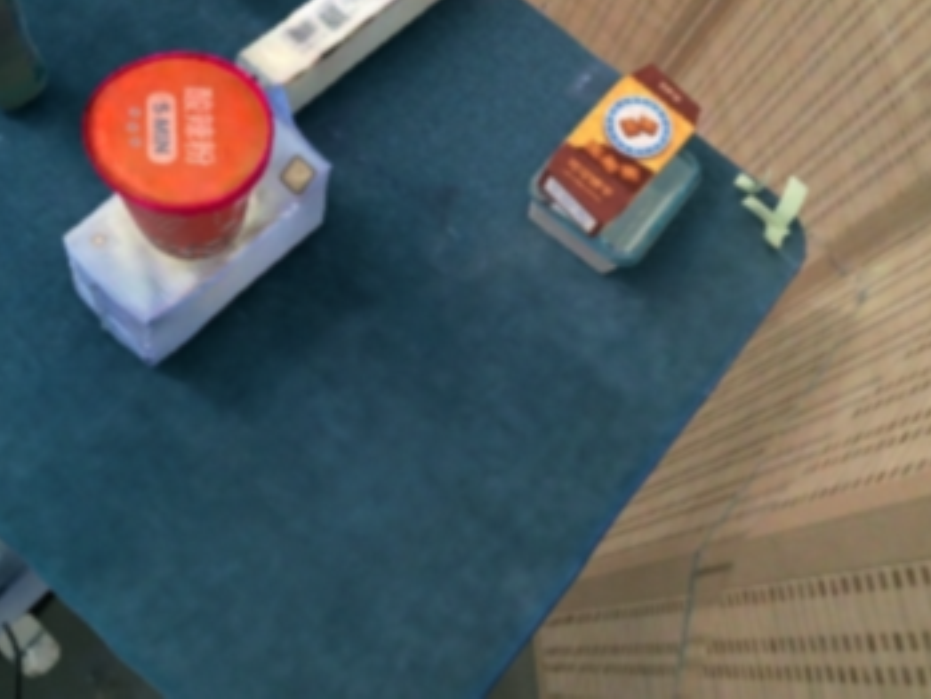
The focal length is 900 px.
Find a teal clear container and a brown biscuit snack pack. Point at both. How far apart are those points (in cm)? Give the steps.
Teal clear container: pixel (601, 262), depth ≈ 80.6 cm
Brown biscuit snack pack: pixel (598, 190), depth ≈ 75.8 cm
Gap in the image plane ≈ 5.9 cm
Depth gap = 80.6 − 75.8 = 4.8 cm
Straight-line distance = √(gap in the image plane² + depth gap²) = √(5.9² + 4.8²) = 7.6 cm
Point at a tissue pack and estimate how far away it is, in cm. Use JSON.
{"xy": [164, 297], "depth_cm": 66.7}
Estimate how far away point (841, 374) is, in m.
0.91
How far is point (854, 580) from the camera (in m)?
0.66
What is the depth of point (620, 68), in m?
1.67
